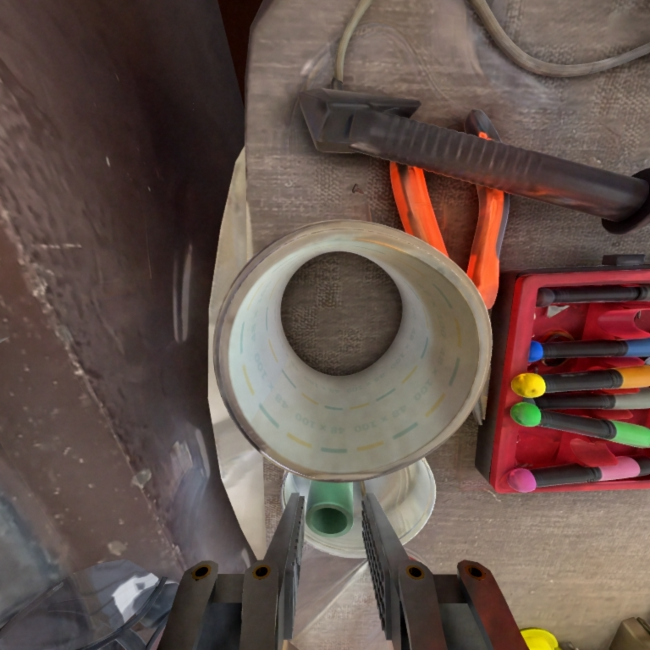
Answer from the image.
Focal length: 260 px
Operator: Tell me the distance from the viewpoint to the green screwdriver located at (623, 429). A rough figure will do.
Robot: 14 centimeters or so.
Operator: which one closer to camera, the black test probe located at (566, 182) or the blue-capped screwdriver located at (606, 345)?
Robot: The black test probe is nearer.
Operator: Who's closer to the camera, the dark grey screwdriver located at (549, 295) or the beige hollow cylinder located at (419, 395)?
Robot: the beige hollow cylinder
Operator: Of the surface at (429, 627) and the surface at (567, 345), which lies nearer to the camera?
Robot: The surface at (429, 627) is closer to the camera.
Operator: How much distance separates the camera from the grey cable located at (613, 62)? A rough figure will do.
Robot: Depth: 12 centimeters.
